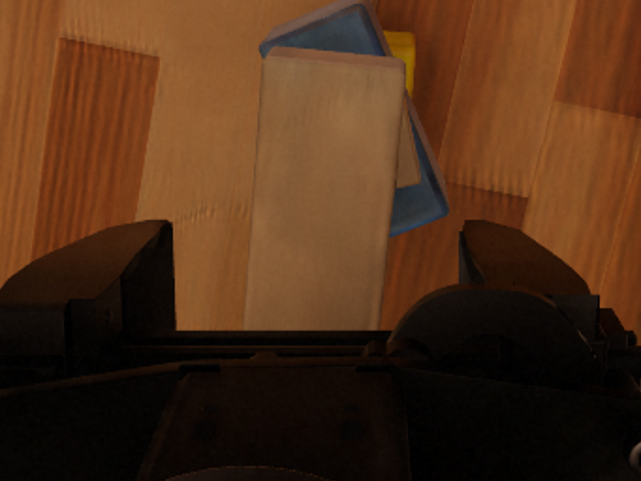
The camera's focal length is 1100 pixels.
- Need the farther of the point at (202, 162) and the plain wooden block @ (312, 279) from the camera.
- The point at (202, 162).
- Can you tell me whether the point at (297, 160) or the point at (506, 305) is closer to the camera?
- The point at (506, 305).
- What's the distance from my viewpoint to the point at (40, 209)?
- 357 millimeters.
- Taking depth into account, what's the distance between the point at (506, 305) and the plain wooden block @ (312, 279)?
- 89 millimeters.
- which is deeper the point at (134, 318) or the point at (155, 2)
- The point at (155, 2).
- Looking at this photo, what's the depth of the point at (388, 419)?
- 126 millimeters.
